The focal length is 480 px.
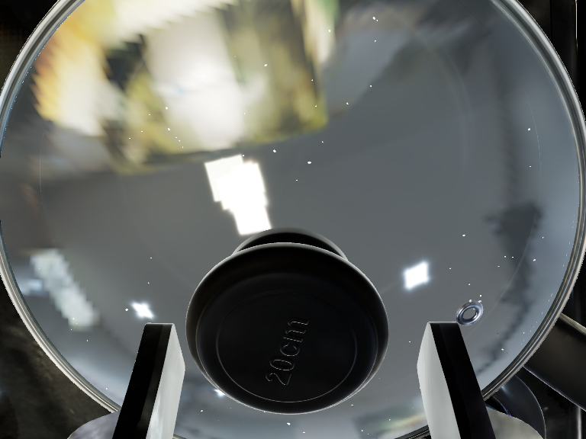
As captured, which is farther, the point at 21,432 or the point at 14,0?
the point at 21,432

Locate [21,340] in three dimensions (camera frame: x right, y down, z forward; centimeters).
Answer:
(-18.0, 8.0, 32.1)

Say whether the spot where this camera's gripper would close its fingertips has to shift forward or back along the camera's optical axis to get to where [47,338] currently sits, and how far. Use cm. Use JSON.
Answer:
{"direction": "forward", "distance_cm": 4.3}

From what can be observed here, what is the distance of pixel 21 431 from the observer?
354 mm

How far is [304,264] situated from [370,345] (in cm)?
2.7

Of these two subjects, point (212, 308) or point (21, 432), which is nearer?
point (212, 308)

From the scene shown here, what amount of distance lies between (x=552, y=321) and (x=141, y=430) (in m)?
0.147

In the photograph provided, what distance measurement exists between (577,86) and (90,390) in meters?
0.273

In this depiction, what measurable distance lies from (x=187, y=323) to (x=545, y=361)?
6.84 inches

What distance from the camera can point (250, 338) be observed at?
11.8 centimetres

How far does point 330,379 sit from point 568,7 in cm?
22.3

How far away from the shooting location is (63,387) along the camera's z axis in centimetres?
33.7

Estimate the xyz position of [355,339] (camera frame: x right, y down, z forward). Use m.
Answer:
(0.015, 0.029, 0.118)

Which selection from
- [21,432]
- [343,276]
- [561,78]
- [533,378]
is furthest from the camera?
[21,432]

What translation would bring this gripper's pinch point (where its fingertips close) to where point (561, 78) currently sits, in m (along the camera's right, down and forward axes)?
(0.076, -0.072, 0.005)

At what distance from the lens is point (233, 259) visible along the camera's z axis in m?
0.115

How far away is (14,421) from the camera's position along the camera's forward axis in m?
0.350

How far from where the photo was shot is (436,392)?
0.118 metres

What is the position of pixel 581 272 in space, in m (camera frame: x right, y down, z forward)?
(0.177, 0.032, 0.297)

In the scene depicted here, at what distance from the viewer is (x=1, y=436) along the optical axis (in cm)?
35.6

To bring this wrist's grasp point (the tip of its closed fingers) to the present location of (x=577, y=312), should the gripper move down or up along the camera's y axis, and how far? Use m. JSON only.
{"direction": "down", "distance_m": 0.029}

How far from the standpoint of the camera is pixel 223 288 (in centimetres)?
11.4

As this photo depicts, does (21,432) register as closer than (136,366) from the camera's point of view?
No

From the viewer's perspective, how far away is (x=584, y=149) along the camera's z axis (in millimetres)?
152

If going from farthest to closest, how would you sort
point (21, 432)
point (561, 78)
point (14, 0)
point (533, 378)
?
point (21, 432) > point (533, 378) > point (14, 0) > point (561, 78)

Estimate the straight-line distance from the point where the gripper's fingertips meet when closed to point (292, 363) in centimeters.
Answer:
1.9

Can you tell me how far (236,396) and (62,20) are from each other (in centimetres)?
11.5
